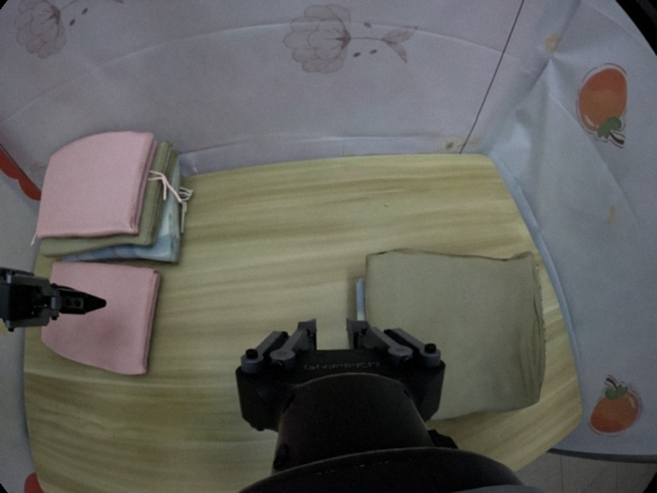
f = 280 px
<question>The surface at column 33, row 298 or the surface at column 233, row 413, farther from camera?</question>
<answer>The surface at column 233, row 413.</answer>
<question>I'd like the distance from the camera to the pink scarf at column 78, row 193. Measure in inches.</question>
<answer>Approx. 11.5 in.</answer>
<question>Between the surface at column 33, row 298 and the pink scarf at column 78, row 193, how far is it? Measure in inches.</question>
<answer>Approx. 8.4 in.</answer>
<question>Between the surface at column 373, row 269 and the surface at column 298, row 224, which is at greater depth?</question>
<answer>The surface at column 298, row 224.</answer>
